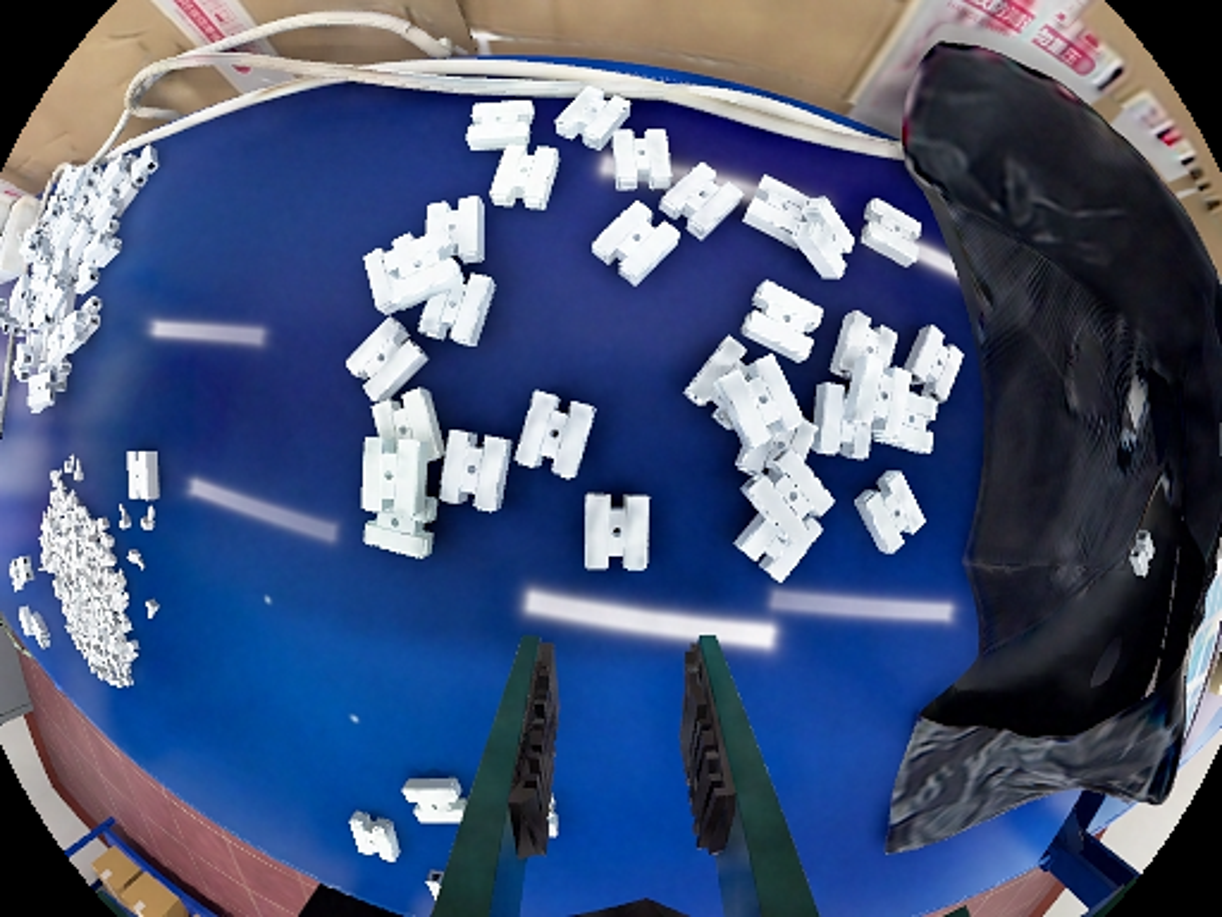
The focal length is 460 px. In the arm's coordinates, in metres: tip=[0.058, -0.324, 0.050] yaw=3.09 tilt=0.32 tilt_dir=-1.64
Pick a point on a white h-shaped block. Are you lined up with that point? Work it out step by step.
White h-shaped block: pixel (636, 514)
Spot straight below the gripper: (616, 630)
Error right in the picture: about 0.005 m
Error up in the picture: about 0.037 m
Picture right, in the arm's axes = (cos(yaw), sin(yaw)) = (cos(3.09), sin(3.09)) = (-0.999, 0.052)
Picture up, in the arm's axes = (-sin(yaw), cos(yaw)) = (-0.052, -0.999)
Move = error right * picture right + error up * picture up = 0.005 * (-0.999, 0.052) + 0.037 * (-0.052, -0.999) = (-0.007, -0.037) m
Goal = tip + move = (0.058, -0.324) + (-0.007, -0.037) = (0.051, -0.361) m
Distance to move = sqrt((-0.007)^2 + (-0.037)^2) = 0.038 m
Lined up (within 0.02 m)? 0.038 >= 0.02, so no
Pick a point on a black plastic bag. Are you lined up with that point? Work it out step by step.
Black plastic bag: pixel (1046, 199)
Spot straight below the gripper: (616, 630)
Error right in the picture: about 0.169 m
Error up in the picture: about 0.154 m
Picture right, in the arm's axes = (cos(yaw), sin(yaw)) = (cos(3.09), sin(3.09)) = (-0.999, 0.052)
Picture up, in the arm's axes = (-sin(yaw), cos(yaw)) = (-0.052, -0.999)
Move = error right * picture right + error up * picture up = 0.169 * (-0.999, 0.052) + 0.154 * (-0.052, -0.999) = (-0.177, -0.145) m
Goal = tip + move = (0.058, -0.324) + (-0.177, -0.145) = (-0.119, -0.469) m
Distance to move = sqrt((-0.177)^2 + (-0.145)^2) = 0.229 m
Lined up (within 0.02 m)? 0.229 >= 0.02, so no
